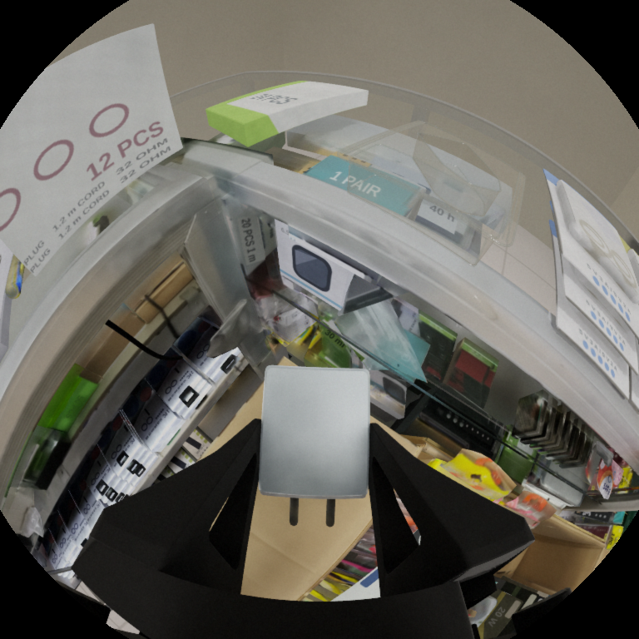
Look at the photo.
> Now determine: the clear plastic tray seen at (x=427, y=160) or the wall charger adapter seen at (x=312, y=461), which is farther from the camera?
clear plastic tray
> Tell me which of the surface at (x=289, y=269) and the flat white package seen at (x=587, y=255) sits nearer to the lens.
flat white package seen at (x=587, y=255)
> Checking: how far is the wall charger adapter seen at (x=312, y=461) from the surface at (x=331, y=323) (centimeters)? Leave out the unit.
48.2
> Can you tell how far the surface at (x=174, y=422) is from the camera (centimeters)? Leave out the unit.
42.2
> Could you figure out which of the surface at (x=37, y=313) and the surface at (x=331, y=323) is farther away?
surface at (x=331, y=323)
